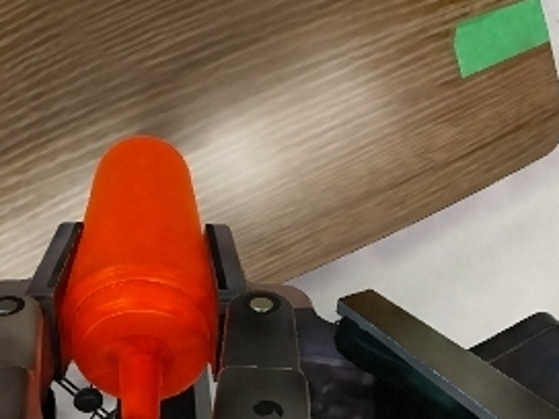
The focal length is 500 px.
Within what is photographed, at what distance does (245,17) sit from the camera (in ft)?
0.63

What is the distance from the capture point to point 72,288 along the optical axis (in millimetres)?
90

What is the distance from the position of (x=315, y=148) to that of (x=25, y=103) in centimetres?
12.7

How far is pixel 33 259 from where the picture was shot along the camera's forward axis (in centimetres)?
21.0

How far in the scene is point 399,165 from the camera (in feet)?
0.75

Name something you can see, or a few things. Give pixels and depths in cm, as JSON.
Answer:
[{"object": "orange-red sauce bottle", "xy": [148, 210], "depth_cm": 11.2}]

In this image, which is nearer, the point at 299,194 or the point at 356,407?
the point at 356,407

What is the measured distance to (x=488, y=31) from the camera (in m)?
0.21

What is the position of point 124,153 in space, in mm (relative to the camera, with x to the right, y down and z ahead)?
(-48, -18, 150)

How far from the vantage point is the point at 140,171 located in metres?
0.14

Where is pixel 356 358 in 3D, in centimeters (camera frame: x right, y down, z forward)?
(1.3, 2.4, 7.8)

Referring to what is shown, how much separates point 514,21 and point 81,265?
0.736 feet

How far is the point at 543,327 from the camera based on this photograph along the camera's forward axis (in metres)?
0.25

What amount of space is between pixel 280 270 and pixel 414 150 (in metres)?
0.08

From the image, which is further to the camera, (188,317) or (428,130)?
(428,130)

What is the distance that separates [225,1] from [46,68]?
7.9 cm

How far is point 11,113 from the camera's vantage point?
18.5 centimetres
